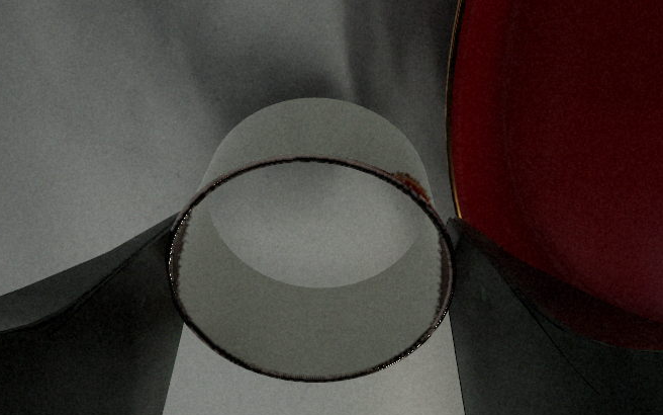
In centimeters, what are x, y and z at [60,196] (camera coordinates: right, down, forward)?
(-9.4, -0.4, 19.1)

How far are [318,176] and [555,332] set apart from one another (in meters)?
0.121

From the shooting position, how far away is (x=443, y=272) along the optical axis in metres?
0.133

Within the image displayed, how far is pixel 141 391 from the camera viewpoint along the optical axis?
0.112m

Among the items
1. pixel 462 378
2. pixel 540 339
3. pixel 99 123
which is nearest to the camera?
pixel 540 339

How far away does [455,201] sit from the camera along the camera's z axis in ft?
0.499

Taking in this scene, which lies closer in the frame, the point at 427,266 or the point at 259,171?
the point at 427,266

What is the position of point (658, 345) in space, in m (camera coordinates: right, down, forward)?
(0.037, 0.016, 0.061)

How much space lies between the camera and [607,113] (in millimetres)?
167

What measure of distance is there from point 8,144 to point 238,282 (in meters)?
0.090

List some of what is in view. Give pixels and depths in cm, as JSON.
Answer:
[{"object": "silver round cutter ring", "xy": [214, 291], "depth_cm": 15.1}]

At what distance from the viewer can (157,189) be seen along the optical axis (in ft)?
0.619

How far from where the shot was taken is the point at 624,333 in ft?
0.228

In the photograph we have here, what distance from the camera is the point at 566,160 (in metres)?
0.177

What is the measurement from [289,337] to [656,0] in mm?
140

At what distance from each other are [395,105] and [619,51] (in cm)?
6.7

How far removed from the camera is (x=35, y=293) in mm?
88

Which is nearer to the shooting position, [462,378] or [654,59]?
[462,378]
